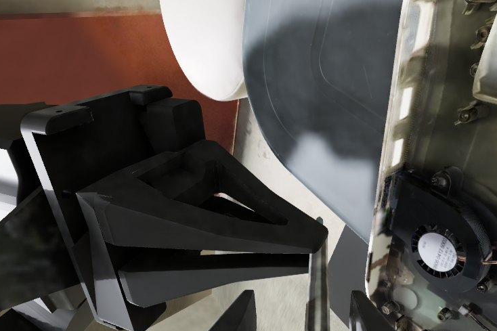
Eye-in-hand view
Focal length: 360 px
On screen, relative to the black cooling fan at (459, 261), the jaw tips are lower.
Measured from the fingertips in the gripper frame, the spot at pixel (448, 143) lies 6.6cm right, 2.4cm up and 7.8cm forward.
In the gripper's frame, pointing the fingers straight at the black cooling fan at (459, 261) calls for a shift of 7.5cm right and 2.8cm down.
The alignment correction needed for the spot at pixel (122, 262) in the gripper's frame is 7.2cm left and 1.0cm down.
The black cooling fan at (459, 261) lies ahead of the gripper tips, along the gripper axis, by 5.9cm.
